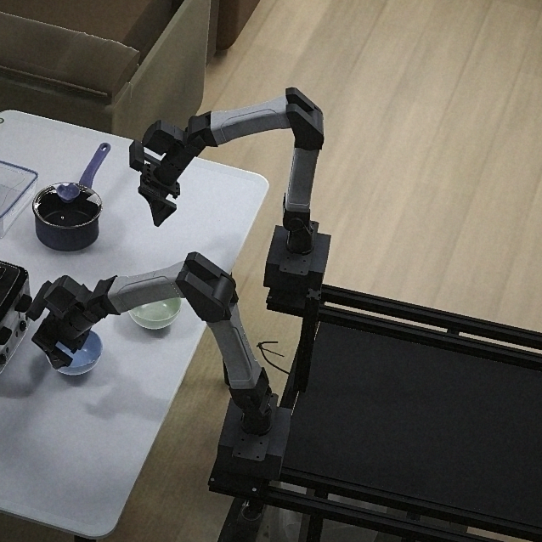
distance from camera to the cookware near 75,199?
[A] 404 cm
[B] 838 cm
A
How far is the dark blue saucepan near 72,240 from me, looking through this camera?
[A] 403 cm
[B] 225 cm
A
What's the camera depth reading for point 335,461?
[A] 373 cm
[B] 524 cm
A
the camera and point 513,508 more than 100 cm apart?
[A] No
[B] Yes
B
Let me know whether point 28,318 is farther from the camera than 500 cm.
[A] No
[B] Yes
A
